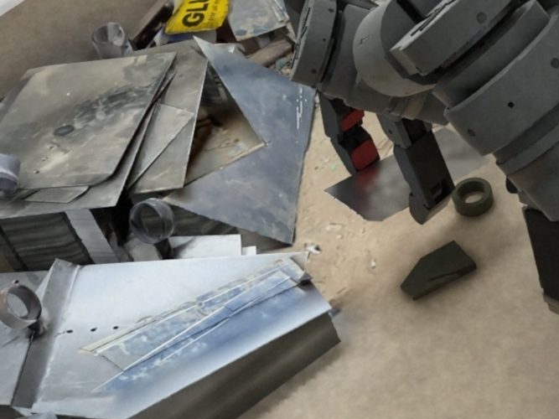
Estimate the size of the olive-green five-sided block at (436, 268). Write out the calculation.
True span ≈ 9.6 cm
Edges: (400, 288), (466, 253)
Span in pixels = √((466 − 400)² + (288 − 253)²) = 75 px
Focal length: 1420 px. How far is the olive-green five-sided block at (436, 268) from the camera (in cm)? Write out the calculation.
Distance = focal length × true span / span in pixels = 1420 × 9.6 / 75 = 181.8 cm
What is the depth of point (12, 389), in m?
1.713
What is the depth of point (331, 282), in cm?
186.6
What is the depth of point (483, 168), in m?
1.922
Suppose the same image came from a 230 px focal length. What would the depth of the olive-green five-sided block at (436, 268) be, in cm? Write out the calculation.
Distance = focal length × true span / span in pixels = 230 × 9.6 / 75 = 29.4 cm
